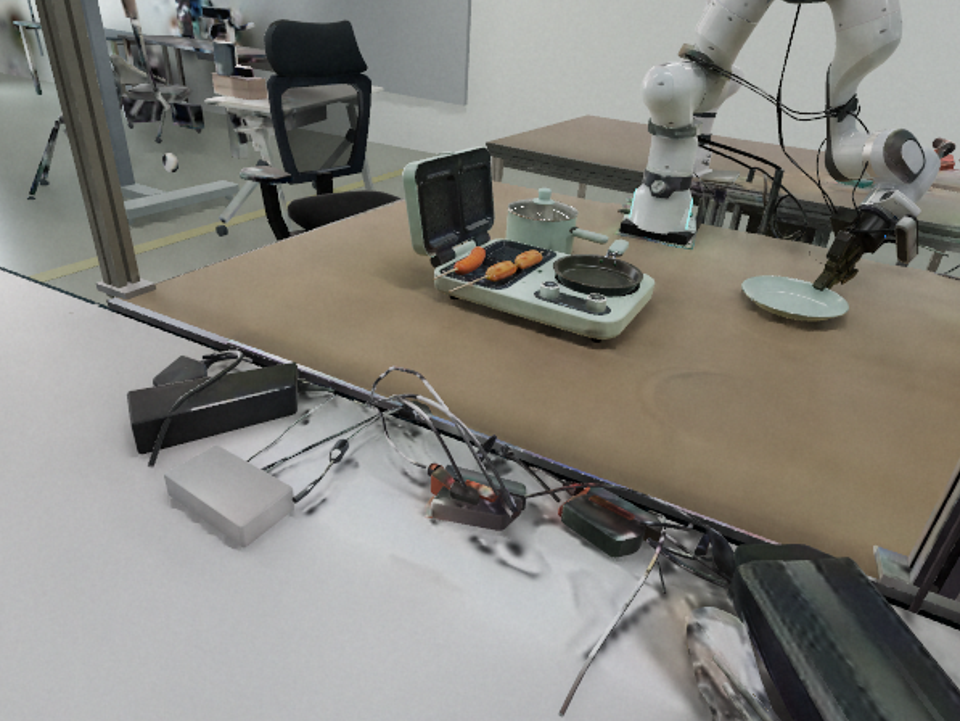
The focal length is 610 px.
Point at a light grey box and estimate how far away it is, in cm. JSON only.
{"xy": [217, 486], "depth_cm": 62.5}
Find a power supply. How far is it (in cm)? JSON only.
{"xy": [857, 660], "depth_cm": 49.2}
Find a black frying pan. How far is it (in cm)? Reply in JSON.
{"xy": [592, 269], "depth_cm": 118.2}
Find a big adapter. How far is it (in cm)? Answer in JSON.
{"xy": [148, 412], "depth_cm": 70.1}
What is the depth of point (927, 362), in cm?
105.0
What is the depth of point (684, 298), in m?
1.219
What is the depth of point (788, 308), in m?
1.199
